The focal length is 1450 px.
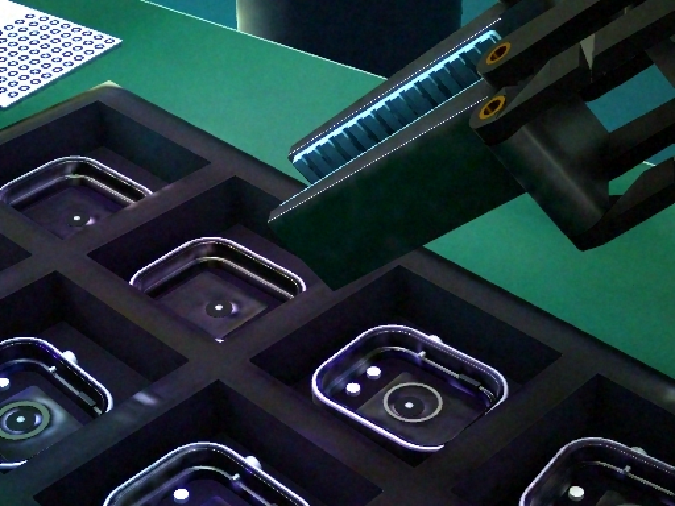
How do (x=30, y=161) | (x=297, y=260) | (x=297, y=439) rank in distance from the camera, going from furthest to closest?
(x=30, y=161) → (x=297, y=260) → (x=297, y=439)

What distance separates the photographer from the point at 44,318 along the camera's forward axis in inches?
18.71

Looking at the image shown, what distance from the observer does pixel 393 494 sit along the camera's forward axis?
386 mm

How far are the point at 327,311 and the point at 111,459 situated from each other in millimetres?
86

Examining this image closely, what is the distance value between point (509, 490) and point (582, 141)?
0.155m

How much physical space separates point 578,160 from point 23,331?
24.6cm

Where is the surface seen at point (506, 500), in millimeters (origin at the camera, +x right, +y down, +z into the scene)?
(48, 70, 412)

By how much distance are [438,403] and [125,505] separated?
0.100 metres

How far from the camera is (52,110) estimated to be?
556mm

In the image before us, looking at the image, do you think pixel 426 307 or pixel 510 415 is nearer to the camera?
pixel 510 415

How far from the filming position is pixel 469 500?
1.305 feet

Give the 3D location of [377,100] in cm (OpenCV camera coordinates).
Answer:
(0.9, -3.5, 33.3)

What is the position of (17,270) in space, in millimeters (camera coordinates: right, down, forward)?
(-103, 6, 471)

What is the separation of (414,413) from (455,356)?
23 mm

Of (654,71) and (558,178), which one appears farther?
(654,71)

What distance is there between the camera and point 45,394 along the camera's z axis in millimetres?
446

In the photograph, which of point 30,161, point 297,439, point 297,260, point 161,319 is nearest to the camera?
point 297,439

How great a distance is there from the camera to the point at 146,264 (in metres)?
0.501

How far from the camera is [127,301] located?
457mm

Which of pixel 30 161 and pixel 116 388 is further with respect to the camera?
pixel 30 161

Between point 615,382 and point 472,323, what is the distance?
0.054 meters

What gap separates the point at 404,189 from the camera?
0.311 m

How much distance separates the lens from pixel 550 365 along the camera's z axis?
0.429 metres
